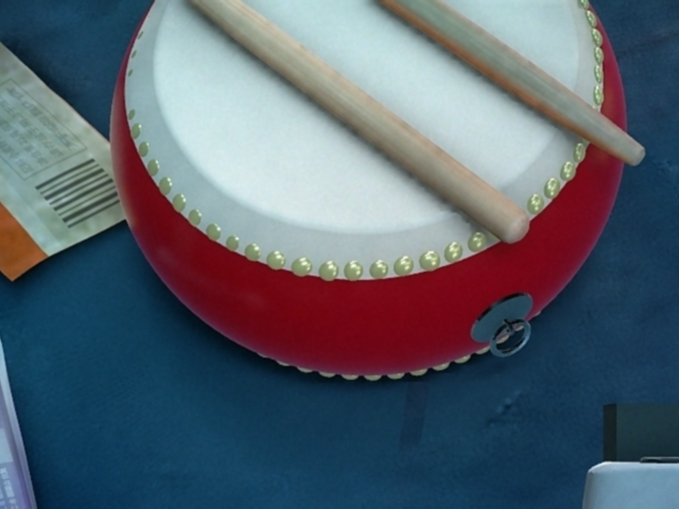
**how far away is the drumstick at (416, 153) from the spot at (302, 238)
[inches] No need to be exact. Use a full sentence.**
The distance of the spot at (302, 238) from the drumstick at (416, 153) is about 2 inches.

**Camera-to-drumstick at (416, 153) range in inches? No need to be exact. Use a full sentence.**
Along the camera's viewing axis, the drumstick at (416, 153) is 30 inches out.

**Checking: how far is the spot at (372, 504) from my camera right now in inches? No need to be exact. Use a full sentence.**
In this image, the depth of the spot at (372, 504) is roughly 33 inches.

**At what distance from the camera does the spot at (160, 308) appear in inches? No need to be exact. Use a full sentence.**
The range from the camera to the spot at (160, 308) is 35 inches.

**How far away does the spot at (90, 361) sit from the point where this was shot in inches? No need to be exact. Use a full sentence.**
The range from the camera to the spot at (90, 361) is 35 inches.

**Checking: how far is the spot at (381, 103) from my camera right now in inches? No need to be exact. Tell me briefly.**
The spot at (381, 103) sits 31 inches from the camera.

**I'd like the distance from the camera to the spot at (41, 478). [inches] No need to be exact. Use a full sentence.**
Looking through the camera, the spot at (41, 478) is about 33 inches away.

